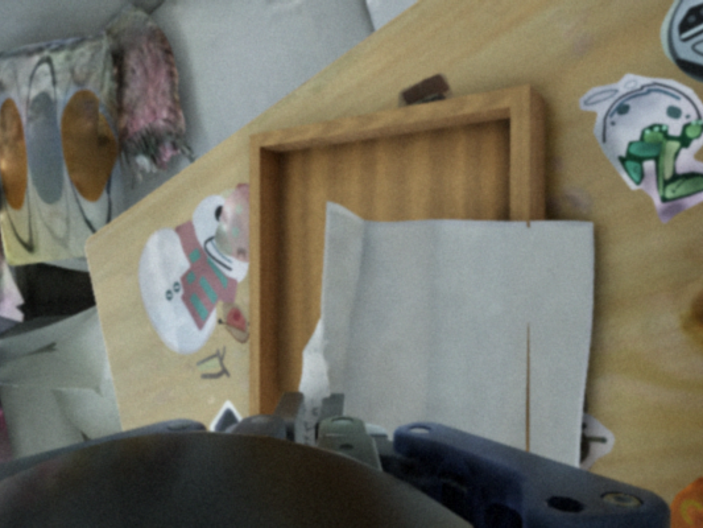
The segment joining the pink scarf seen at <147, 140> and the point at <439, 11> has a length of 1060 millimetres.
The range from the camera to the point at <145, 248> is 407 millimetres.
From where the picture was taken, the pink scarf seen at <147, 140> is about 1197 millimetres away.
